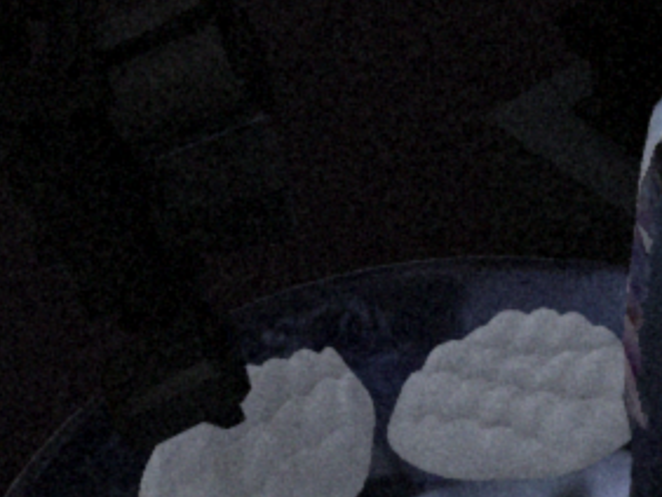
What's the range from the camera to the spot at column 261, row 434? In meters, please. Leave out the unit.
1.50
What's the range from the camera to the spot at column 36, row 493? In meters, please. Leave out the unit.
1.51
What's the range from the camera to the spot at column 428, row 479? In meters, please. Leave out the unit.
1.51
